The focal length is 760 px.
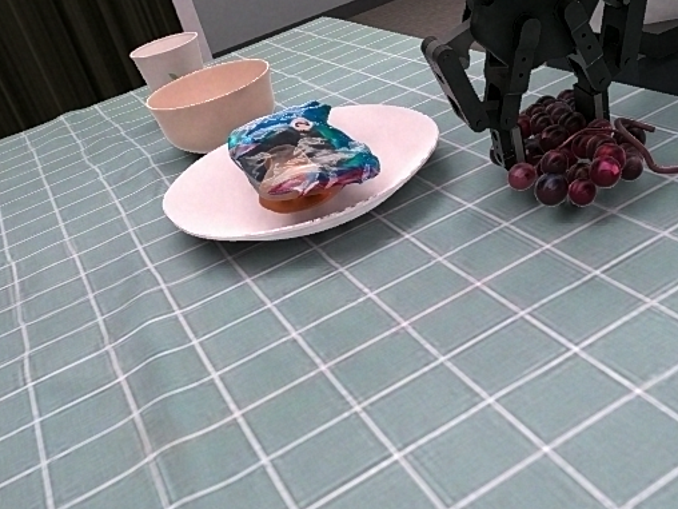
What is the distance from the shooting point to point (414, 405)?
0.344 meters

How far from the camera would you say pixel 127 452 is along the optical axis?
1.221ft

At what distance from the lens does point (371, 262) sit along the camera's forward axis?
0.461 meters

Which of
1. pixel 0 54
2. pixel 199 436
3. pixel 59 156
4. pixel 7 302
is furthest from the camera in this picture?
pixel 0 54

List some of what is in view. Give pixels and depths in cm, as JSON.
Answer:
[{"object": "blue snack bag", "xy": [286, 147], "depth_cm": 50.7}]

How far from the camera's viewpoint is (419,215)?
494 mm

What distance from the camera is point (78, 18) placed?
1.494m

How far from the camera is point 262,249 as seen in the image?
51.5 centimetres

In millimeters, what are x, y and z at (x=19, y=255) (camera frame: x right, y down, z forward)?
(-254, 1, 620)

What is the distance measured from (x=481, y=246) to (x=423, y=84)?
0.311 metres

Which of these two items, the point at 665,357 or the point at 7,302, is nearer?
the point at 665,357

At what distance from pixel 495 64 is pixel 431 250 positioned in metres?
0.118

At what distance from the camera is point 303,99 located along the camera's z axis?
0.771 m

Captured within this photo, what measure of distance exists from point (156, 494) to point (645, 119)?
399 mm

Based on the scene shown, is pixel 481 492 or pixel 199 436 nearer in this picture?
pixel 481 492

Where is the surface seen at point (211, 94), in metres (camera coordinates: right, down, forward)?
(-0.125, -0.157, 0.751)

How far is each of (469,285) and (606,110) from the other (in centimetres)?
15.6

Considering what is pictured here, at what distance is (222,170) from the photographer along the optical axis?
1.983ft
